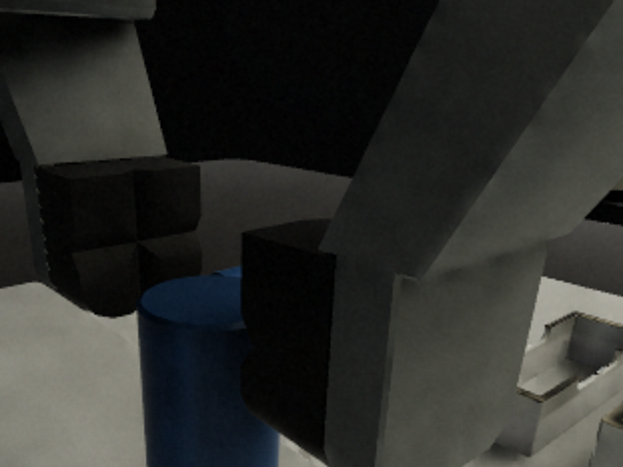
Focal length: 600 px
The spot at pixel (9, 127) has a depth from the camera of 7.4 cm.
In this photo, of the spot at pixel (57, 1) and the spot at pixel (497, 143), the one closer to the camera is the spot at pixel (497, 143).
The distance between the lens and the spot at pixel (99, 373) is 11.6 cm.
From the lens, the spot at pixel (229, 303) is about 6.2 cm away.
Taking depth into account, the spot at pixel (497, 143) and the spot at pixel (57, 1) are 6.2 cm apart.
